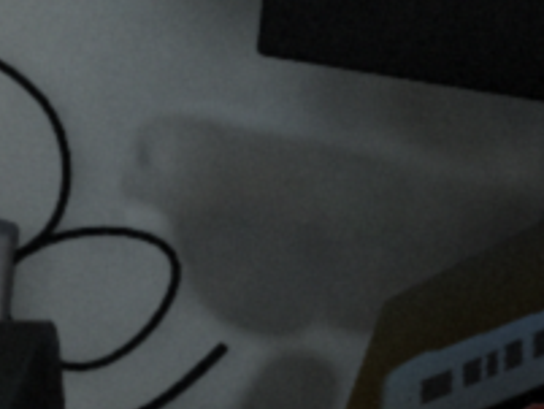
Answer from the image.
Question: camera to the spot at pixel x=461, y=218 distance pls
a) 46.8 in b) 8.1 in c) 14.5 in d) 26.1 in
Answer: a)

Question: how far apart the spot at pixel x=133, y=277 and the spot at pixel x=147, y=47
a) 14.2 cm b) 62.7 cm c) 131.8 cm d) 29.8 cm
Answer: a)

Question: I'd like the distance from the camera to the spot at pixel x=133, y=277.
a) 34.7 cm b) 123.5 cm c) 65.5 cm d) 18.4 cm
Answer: b)

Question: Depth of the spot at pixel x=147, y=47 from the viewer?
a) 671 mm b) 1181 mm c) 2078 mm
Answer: b)

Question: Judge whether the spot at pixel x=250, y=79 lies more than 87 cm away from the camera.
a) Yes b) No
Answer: a)

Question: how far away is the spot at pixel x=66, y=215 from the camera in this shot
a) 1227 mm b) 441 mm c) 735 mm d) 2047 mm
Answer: a)

